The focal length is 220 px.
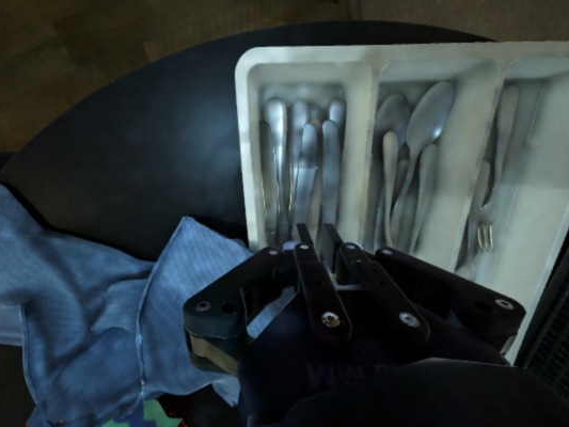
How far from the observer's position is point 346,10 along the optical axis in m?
0.79

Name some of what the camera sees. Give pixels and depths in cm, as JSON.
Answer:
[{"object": "knife", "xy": [312, 228], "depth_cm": 22.6}, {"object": "silver utensil", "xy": [429, 162], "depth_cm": 21.4}]

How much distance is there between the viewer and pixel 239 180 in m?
0.22

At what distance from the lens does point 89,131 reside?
19.8 centimetres

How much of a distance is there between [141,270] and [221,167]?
13.7 cm

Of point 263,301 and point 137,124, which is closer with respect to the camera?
point 263,301

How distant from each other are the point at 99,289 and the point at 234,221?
13.8 centimetres

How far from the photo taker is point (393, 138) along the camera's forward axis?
20.4cm

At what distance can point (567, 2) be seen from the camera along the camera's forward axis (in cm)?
81.8

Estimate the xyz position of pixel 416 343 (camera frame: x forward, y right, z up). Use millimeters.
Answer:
(67, 40, -39)

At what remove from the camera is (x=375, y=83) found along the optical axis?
15.9 cm

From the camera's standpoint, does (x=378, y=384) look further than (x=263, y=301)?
No

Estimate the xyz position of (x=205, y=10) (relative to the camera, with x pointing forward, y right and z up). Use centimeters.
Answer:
(75.9, -28.0, 71.2)

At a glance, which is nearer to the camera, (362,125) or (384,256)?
(384,256)

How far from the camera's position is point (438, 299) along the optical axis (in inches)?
4.41

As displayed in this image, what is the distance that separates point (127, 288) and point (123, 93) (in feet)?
0.58

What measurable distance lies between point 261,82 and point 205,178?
0.10 m

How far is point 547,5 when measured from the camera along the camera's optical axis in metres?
0.82
